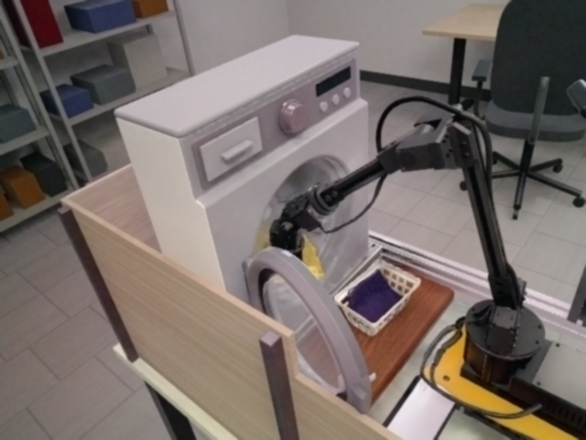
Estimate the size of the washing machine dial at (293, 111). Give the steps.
True size: about 4.8 cm
Opposite edges: (293, 99), (293, 132)
Size in pixels = 132 - 99 = 33 px
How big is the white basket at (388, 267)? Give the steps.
True size: about 14.5 cm
Opposite edges: (348, 321), (401, 270)
Size in pixels = sqrt((401 - 348)^2 + (321 - 270)^2) = 74 px
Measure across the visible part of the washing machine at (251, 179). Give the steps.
True size: about 39.5 cm
Opposite edges: (151, 221), (367, 131)
Size in pixels = sqrt((367 - 151)^2 + (221 - 131)^2) = 234 px
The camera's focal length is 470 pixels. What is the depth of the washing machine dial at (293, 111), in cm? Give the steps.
Depth = focal length * true size / size in pixels = 470 * 4.8 / 33 = 68.4 cm
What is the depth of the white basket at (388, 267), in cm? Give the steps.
Depth = focal length * true size / size in pixels = 470 * 14.5 / 74 = 92.1 cm
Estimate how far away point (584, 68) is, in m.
2.009
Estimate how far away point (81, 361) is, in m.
2.008
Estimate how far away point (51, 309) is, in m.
2.293
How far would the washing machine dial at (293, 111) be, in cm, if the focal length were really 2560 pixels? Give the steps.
Depth = focal length * true size / size in pixels = 2560 * 4.8 / 33 = 372.4 cm
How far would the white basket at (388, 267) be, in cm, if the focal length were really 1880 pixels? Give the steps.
Depth = focal length * true size / size in pixels = 1880 * 14.5 / 74 = 368.4 cm
